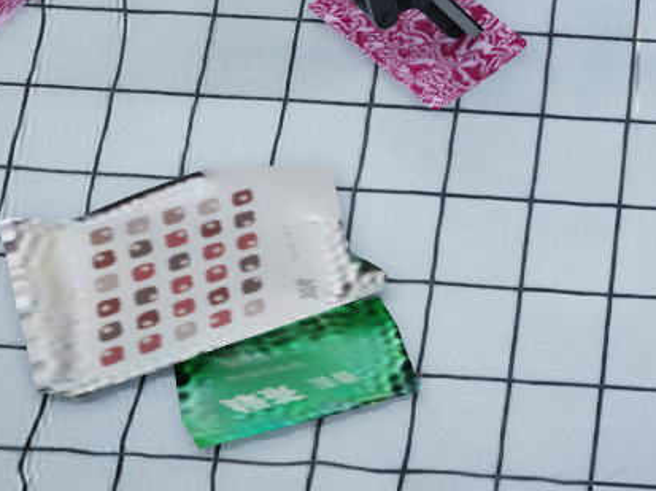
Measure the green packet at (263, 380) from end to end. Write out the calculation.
Physical span: about 9.6 cm
Edges: (179, 405), (403, 341)
Span in the image = sqrt((403 - 179)^2 + (405 - 341)^2) = 233 px
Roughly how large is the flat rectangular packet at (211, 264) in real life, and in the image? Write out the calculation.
Physical span: about 14.2 cm
Edges: (19, 313), (344, 231)
Span in the image = sqrt((344 - 19)^2 + (313 - 231)^2) = 335 px
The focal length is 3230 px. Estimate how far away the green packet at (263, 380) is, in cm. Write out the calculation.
Depth = focal length * physical span / span in the image = 3230 * 9.6 / 233 = 133.1 cm
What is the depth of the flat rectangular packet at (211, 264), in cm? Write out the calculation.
Depth = focal length * physical span / span in the image = 3230 * 14.2 / 335 = 136.9 cm
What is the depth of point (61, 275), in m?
1.370
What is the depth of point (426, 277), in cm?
137.2
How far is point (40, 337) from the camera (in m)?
1.348
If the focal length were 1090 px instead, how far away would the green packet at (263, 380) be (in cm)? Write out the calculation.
Depth = focal length * physical span / span in the image = 1090 * 9.6 / 233 = 44.9 cm
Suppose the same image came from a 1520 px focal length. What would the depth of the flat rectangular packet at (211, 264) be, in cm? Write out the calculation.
Depth = focal length * physical span / span in the image = 1520 * 14.2 / 335 = 64.4 cm
